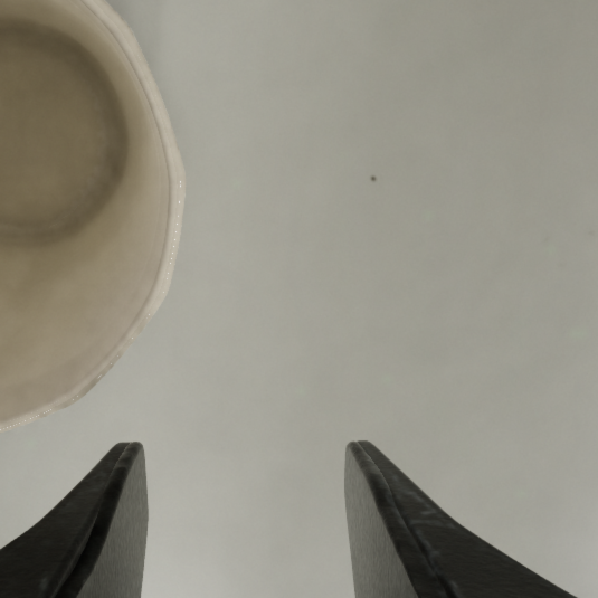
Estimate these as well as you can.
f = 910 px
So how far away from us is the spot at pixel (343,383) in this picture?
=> About 27.9 centimeters
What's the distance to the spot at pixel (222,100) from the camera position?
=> About 25.2 centimeters
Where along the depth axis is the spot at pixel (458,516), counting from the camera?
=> About 29.7 centimeters
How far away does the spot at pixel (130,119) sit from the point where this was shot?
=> About 23.3 centimeters
